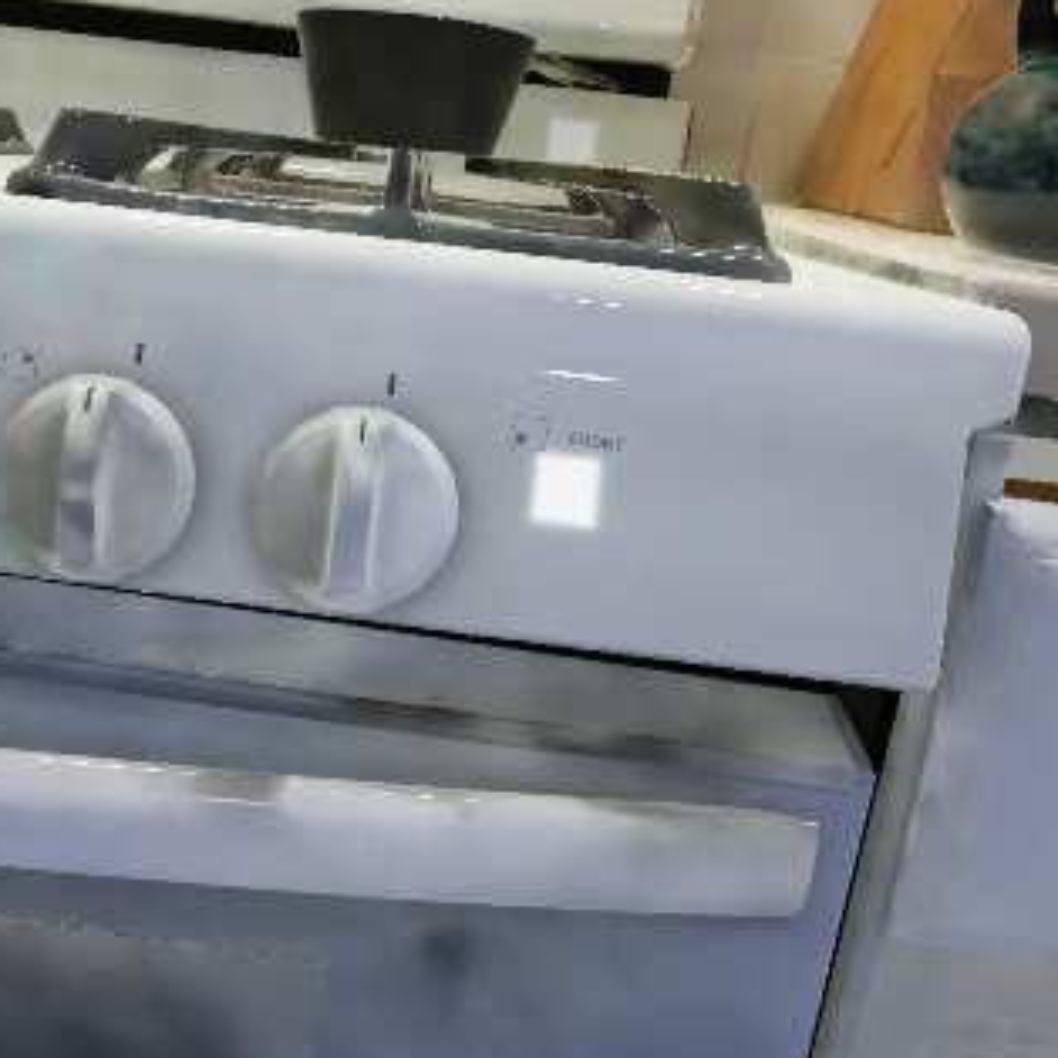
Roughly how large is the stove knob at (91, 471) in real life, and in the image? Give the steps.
True size ≈ 5.7 cm
Edge pixels: (49, 387), (140, 568)
Apparent size = √((140 - 49)² + (568 - 387)²) = 203 px
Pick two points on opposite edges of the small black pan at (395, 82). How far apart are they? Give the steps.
True size ≈ 4.8 cm
Edge pixels: (447, 154), (461, 20)
Apparent size = √((461 - 447)² + (154 - 20)²) = 135 px
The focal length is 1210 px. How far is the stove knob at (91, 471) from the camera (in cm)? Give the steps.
Distance = focal length · true size / apparent size = 1210 · 5.7 / 203 = 34.0 cm
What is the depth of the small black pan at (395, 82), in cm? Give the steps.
Distance = focal length · true size / apparent size = 1210 · 4.8 / 135 = 43.0 cm
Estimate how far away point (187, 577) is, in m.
0.352
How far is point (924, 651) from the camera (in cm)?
34.3
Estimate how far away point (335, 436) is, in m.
0.332
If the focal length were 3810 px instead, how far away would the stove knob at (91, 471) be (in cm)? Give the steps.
Distance = focal length · true size / apparent size = 3810 · 5.7 / 203 = 107.0 cm
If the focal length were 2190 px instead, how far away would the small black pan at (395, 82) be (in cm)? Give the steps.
Distance = focal length · true size / apparent size = 2190 · 4.8 / 135 = 77.9 cm
